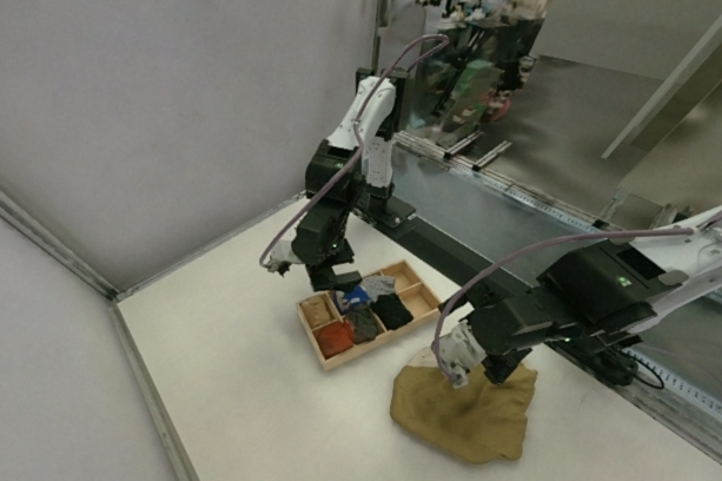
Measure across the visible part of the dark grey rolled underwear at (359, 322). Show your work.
Real size ≈ 7.5 cm
Edge pixels: (356, 310), (365, 342)
Size in the image = √((365 - 356)² + (342 - 310)²) = 33 px
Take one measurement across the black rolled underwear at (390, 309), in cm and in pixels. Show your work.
Real size ≈ 8.5 cm
Edge pixels: (379, 294), (402, 326)
Size in the image = √((402 - 379)² + (326 - 294)²) = 39 px
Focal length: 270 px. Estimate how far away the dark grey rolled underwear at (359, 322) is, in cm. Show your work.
Distance from the camera = focal length · real size / size in the image = 270 · 7.5 / 33 = 61.4 cm
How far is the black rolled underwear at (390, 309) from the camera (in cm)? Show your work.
Distance from the camera = focal length · real size / size in the image = 270 · 8.5 / 39 = 58.8 cm
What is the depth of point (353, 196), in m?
0.384
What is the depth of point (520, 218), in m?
0.872
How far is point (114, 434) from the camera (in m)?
0.429
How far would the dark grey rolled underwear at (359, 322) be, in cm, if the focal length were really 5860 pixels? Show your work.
Distance from the camera = focal length · real size / size in the image = 5860 · 7.5 / 33 = 1331.8 cm
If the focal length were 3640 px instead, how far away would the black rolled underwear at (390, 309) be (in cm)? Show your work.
Distance from the camera = focal length · real size / size in the image = 3640 · 8.5 / 39 = 793.3 cm
